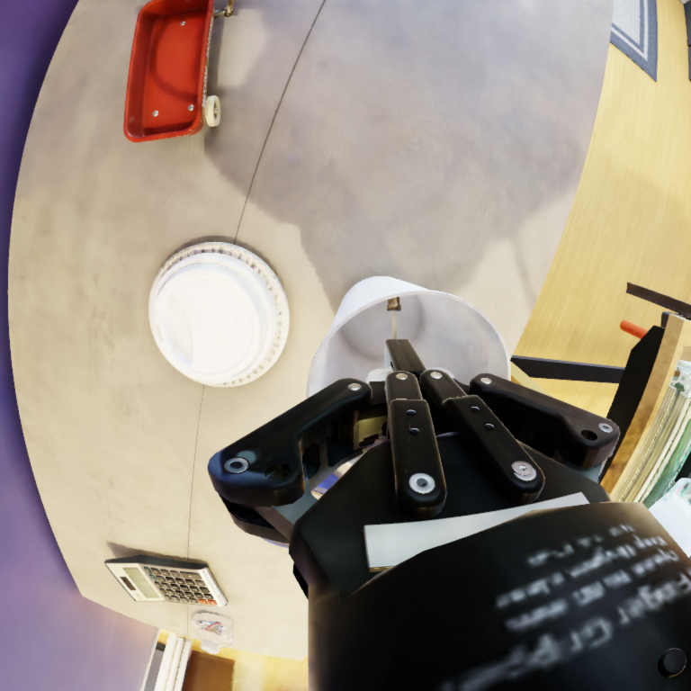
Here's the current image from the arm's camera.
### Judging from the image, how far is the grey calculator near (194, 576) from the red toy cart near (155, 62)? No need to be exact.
About 49 centimeters.

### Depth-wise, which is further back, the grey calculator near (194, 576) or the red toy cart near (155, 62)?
The grey calculator.

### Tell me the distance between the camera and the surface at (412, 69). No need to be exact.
About 18 centimeters.

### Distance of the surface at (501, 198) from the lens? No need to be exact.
About 21 centimeters.

